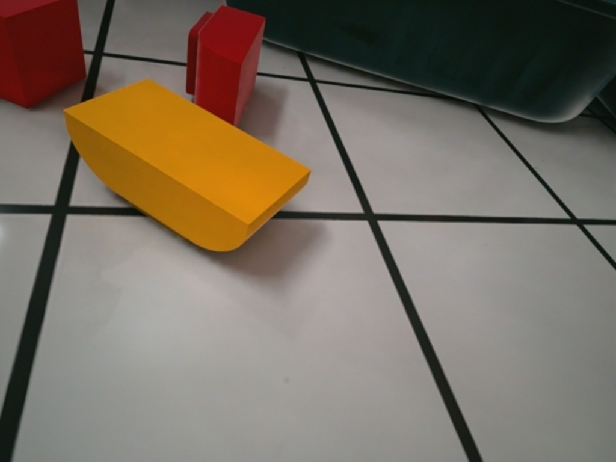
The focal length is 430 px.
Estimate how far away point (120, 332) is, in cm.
10.4
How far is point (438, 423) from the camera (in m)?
0.107
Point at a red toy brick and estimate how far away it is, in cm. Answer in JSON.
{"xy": [232, 58], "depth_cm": 14.7}
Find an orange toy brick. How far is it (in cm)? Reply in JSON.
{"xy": [137, 147], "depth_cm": 11.5}
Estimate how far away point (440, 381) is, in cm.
11.6
